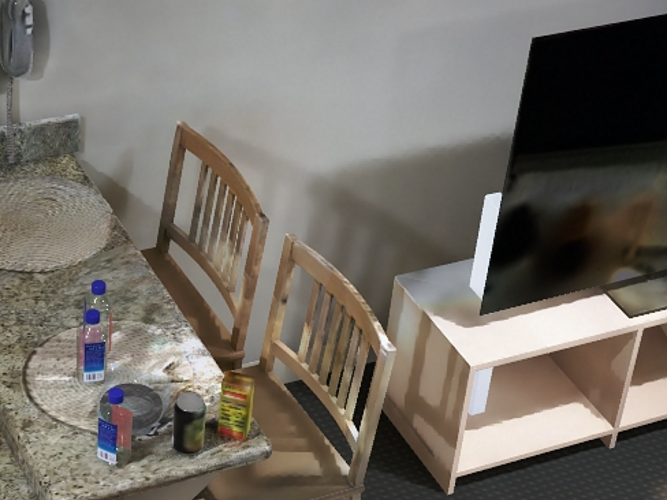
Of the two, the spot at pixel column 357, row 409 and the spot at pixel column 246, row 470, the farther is the spot at pixel column 357, row 409.
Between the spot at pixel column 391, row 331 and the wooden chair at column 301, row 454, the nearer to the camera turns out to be the wooden chair at column 301, row 454.
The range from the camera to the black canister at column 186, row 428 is 12.4 feet.
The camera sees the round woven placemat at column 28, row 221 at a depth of 14.6 feet.
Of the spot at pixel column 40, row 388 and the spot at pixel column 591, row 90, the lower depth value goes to the spot at pixel column 40, row 388.
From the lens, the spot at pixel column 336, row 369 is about 14.1 feet away.
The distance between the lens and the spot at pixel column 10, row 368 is 13.1 feet.
